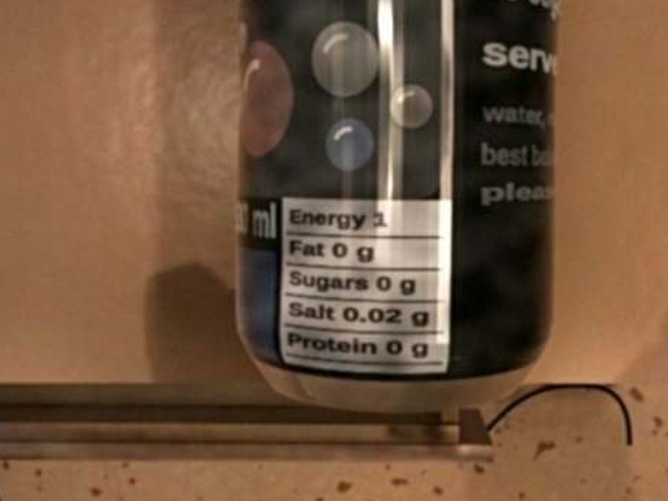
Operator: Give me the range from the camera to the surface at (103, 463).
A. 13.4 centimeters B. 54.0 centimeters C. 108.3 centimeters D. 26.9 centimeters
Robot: C. 108.3 centimeters
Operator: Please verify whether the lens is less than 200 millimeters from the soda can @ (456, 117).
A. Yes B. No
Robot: A. Yes
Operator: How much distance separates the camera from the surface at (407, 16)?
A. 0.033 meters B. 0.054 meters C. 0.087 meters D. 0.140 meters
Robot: D. 0.140 meters
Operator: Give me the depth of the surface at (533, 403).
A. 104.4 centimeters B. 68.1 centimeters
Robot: A. 104.4 centimeters
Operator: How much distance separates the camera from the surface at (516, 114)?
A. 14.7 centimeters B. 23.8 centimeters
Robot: A. 14.7 centimeters
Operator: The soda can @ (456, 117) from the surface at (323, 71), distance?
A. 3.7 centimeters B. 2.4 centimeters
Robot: B. 2.4 centimeters
